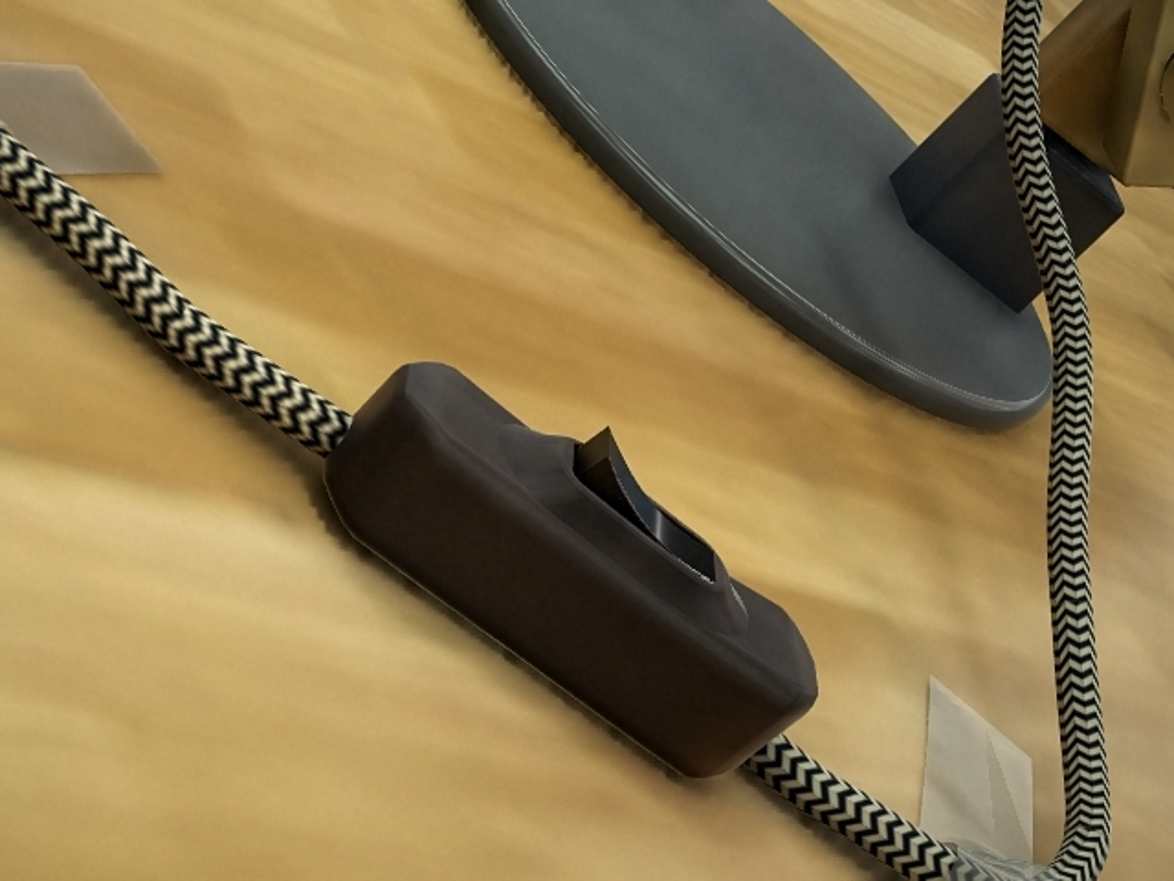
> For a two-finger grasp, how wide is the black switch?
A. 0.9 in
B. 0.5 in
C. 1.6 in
A. 0.9 in
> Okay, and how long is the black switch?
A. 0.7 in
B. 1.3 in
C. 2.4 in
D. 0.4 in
C. 2.4 in
